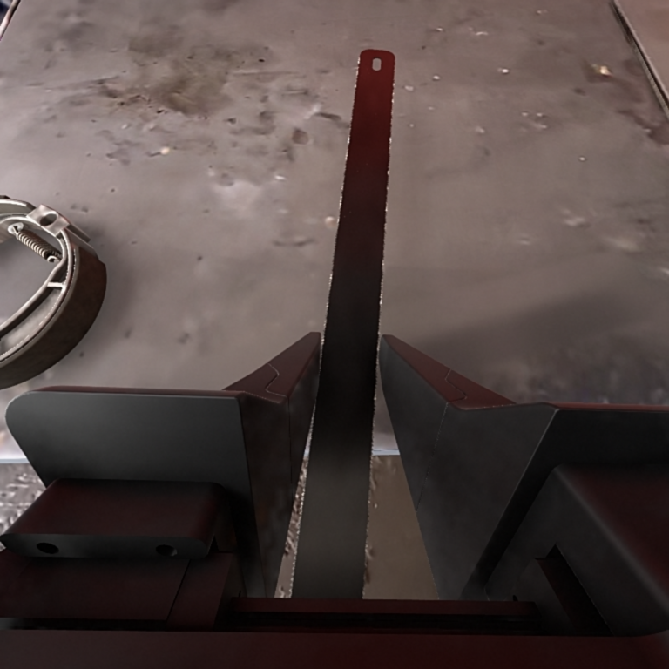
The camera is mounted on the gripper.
Input: does the metal saw blade @ [342, 394] exceed 30 centimetres in distance from the camera
Output: No
Input: Any idea how far the spot at pixel [383, 119] is from the metal saw blade @ [342, 394]? Give it in centimeters.
Output: Going straight from the spot at pixel [383, 119] to the metal saw blade @ [342, 394] covers 15.5 centimetres.
Input: Tell me which of the spot at pixel [659, 424] and the metal brake shoe assembly @ [64, 288] sits nearer to the lens.
Output: Of the spot at pixel [659, 424] and the metal brake shoe assembly @ [64, 288], the shallower in depth is the spot at pixel [659, 424].
Input: Who's closer to the camera, the spot at pixel [57, 279] or the spot at pixel [306, 504]?
Output: Between the spot at pixel [57, 279] and the spot at pixel [306, 504], the one more in the foreground is the spot at pixel [306, 504].
Input: What depth does the camera see the spot at pixel [383, 119] at? Give it in centimeters.
Output: The z-distance from the camera to the spot at pixel [383, 119] is 15.8 centimetres.
Input: If I drew a straight line from the spot at pixel [359, 504] to the metal brake shoe assembly @ [64, 288], how long would it be? Give it in centimeters.
Output: The metal brake shoe assembly @ [64, 288] lies at a distance from the spot at pixel [359, 504] of about 18.5 centimetres.
